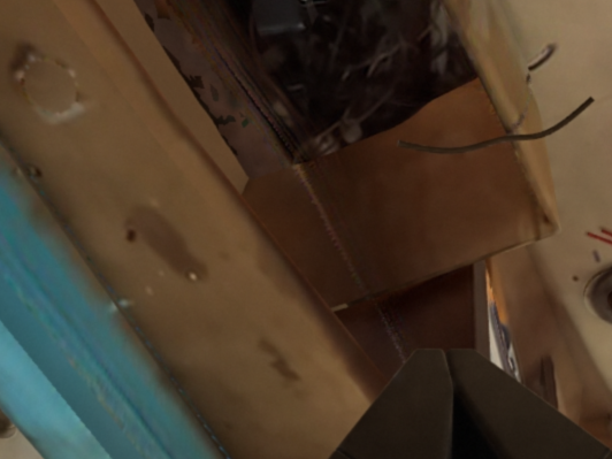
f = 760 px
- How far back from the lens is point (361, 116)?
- 48.5 centimeters
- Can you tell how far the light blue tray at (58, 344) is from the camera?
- 20.6 centimeters
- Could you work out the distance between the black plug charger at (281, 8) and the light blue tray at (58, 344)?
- 29.2 centimeters
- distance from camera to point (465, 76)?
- 47.7 centimeters
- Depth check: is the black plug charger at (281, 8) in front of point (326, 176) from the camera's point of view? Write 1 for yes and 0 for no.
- 1
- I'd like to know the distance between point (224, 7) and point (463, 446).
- 42.0 centimeters
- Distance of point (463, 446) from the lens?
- 8.9 centimeters
